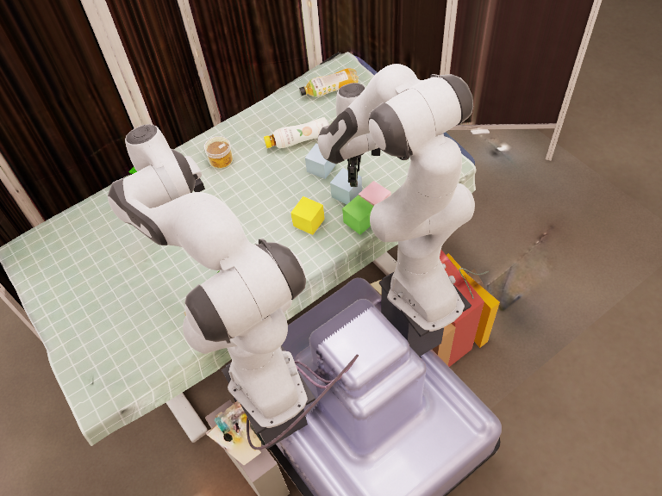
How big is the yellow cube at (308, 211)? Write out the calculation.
Physical size: about 9.8 cm
Edge pixels: (300, 229), (314, 201)
Apparent size = sqrt((314 - 300)^2 + (229 - 201)^2) = 31 px
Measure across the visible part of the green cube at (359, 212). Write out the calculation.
Physical size: about 9.7 cm
Edge pixels: (349, 227), (368, 201)
Apparent size = sqrt((368 - 349)^2 + (227 - 201)^2) = 32 px
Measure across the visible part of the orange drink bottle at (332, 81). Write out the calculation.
Physical size: about 19.1 cm
Edge pixels: (305, 91), (356, 74)
Apparent size = sqrt((356 - 305)^2 + (91 - 74)^2) = 54 px
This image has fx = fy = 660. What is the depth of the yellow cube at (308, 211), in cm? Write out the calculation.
Depth = focal length * physical size / apparent size = 660 * 9.8 / 31 = 208.6 cm
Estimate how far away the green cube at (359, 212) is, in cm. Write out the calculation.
Depth = focal length * physical size / apparent size = 660 * 9.7 / 32 = 200.1 cm
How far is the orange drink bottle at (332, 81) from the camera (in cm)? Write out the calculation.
Depth = focal length * physical size / apparent size = 660 * 19.1 / 54 = 233.4 cm
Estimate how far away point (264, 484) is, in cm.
205.2
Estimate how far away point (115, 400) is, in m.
1.74
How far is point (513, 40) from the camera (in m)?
2.53
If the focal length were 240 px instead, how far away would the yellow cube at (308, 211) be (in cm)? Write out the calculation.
Depth = focal length * physical size / apparent size = 240 * 9.8 / 31 = 75.9 cm
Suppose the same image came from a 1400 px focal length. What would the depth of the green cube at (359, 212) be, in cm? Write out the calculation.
Depth = focal length * physical size / apparent size = 1400 * 9.7 / 32 = 424.4 cm
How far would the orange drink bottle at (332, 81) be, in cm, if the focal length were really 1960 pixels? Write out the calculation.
Depth = focal length * physical size / apparent size = 1960 * 19.1 / 54 = 693.3 cm
